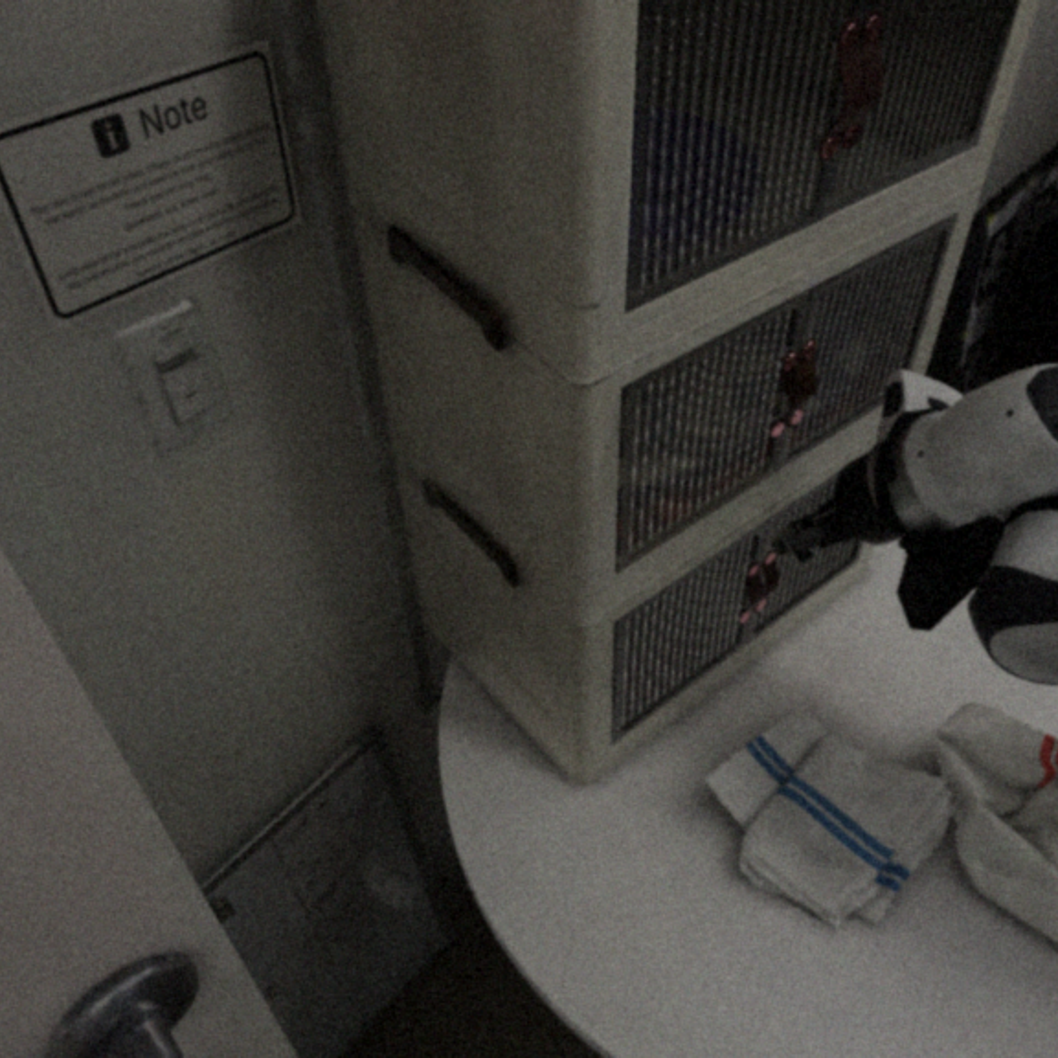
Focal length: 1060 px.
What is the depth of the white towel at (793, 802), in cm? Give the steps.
Actual size: about 21.2 cm
Endpoints: (722, 763), (914, 868)
Size in pixels = sqrt((914 - 722)^2 + (868 - 763)^2) = 219 px
Distance from the camera = focal length * actual size / size in pixels = 1060 * 21.2 / 219 = 102.6 cm
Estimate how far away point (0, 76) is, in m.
0.629
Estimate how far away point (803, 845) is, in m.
1.055
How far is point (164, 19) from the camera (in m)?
0.690
